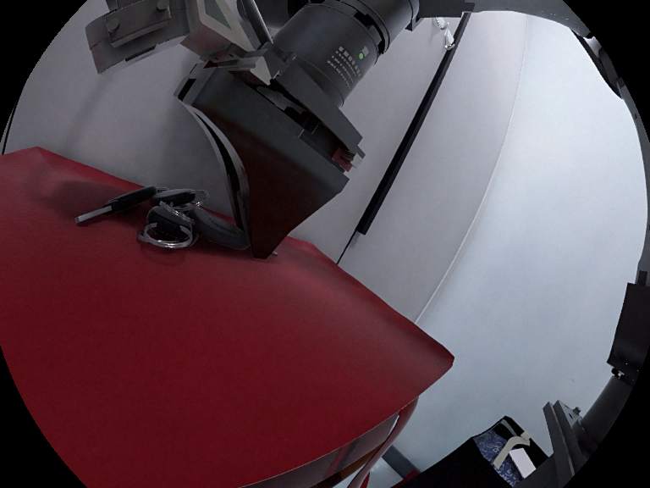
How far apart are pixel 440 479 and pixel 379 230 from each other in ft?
1.899

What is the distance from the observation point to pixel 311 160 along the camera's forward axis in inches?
4.36

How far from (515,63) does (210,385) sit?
108.3 cm

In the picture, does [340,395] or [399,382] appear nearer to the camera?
[340,395]

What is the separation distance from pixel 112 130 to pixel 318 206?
18.4cm

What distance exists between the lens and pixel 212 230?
0.119 meters

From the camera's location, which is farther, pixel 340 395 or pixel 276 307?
pixel 276 307

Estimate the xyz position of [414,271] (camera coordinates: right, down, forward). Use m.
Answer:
(0.201, 0.062, 0.500)

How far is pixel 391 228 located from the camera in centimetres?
37.8

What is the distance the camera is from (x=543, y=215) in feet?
1.529

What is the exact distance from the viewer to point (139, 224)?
0.103 meters

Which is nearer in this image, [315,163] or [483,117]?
[315,163]

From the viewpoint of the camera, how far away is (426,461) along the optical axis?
47.2cm

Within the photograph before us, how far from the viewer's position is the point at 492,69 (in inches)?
15.15

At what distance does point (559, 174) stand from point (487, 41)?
44.0 cm

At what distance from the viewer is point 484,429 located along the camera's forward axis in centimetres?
40.9

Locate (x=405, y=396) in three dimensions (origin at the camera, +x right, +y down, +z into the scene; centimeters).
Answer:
(3.5, 6.6, 8.3)
